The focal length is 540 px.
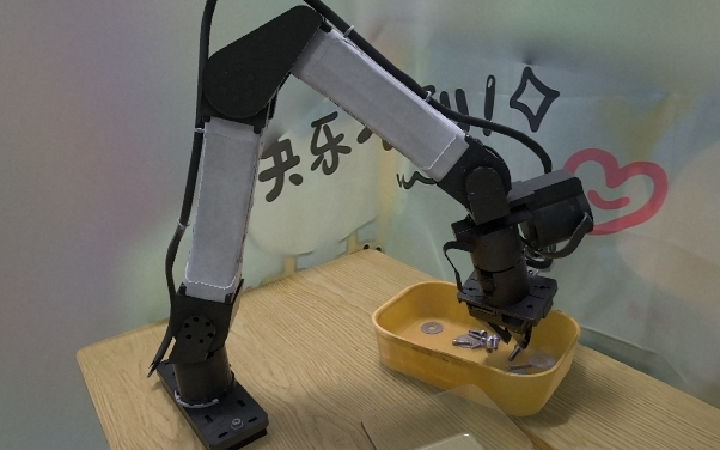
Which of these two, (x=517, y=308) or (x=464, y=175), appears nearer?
(x=464, y=175)

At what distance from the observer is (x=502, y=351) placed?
2.337 feet

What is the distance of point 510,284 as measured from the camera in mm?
590

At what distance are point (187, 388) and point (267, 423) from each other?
10.3 cm

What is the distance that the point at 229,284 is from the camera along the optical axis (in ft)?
1.86

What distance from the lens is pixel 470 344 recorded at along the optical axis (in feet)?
2.38

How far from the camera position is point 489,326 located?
0.65m

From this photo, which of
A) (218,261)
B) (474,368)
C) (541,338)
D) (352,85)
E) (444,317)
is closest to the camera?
(352,85)

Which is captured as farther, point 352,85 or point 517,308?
point 517,308

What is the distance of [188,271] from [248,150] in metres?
0.15

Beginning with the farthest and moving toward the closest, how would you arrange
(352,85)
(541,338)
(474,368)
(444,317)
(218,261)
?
(444,317) > (541,338) > (474,368) > (218,261) > (352,85)

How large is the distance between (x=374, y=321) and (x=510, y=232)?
22.7 centimetres

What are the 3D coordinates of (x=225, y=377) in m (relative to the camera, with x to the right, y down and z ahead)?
(-0.158, 0.179, 0.627)

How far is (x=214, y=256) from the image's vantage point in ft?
1.83

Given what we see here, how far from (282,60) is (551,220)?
311 mm

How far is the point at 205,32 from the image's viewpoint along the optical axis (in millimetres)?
527

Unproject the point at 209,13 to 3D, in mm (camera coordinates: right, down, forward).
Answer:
(-148, -208, 525)

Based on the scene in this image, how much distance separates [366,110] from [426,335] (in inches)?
14.83

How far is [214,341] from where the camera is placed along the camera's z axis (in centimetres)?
58.2

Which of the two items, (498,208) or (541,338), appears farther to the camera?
(541,338)

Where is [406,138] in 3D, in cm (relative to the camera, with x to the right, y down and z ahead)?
(4.5, -8.4, 52.1)

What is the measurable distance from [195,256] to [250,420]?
0.628 ft

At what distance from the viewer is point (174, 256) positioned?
644 millimetres
